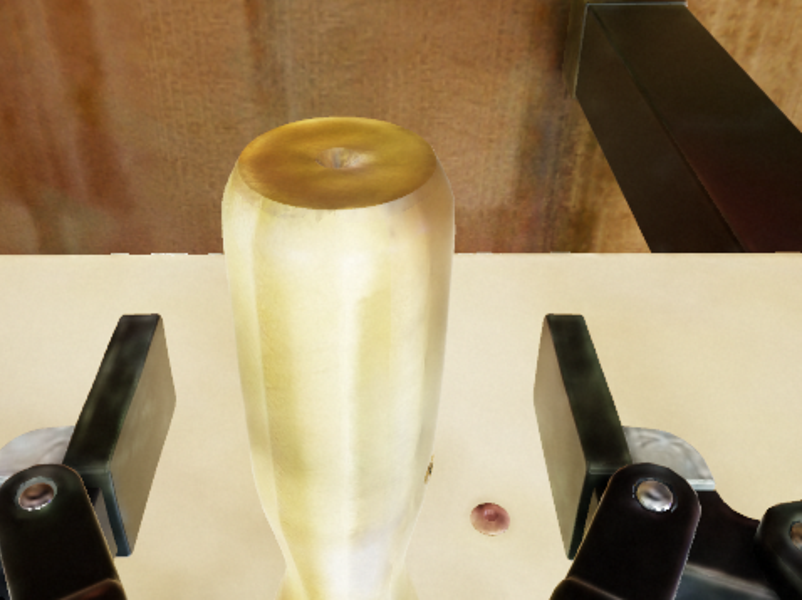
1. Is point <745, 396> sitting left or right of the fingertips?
right
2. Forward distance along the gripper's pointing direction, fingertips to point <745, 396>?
about 136 mm
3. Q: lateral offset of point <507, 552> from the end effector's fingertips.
right 50 mm
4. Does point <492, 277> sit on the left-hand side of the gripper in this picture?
no
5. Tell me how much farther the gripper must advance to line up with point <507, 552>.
about 58 mm
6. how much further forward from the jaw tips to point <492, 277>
about 222 mm
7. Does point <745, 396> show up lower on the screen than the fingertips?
yes
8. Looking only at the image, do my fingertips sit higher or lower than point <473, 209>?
lower
